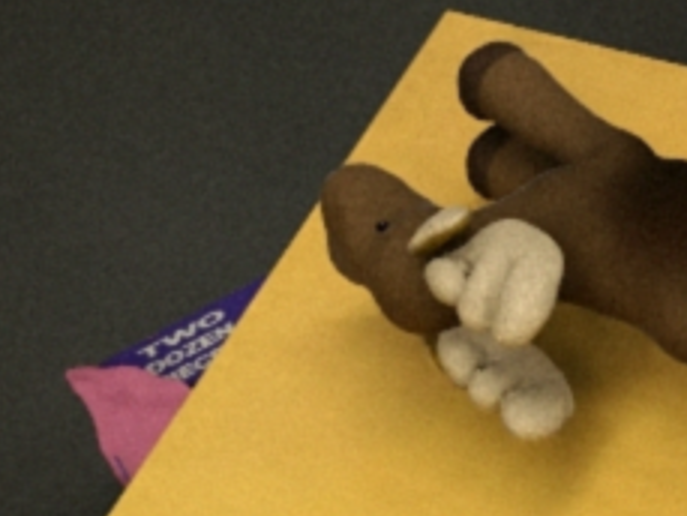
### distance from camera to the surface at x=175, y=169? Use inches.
72.2

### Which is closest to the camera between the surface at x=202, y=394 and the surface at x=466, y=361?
surface at x=466, y=361

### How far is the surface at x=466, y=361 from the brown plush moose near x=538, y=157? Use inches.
4.2

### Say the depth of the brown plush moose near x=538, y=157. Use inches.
26.1

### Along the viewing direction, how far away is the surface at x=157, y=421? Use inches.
52.5

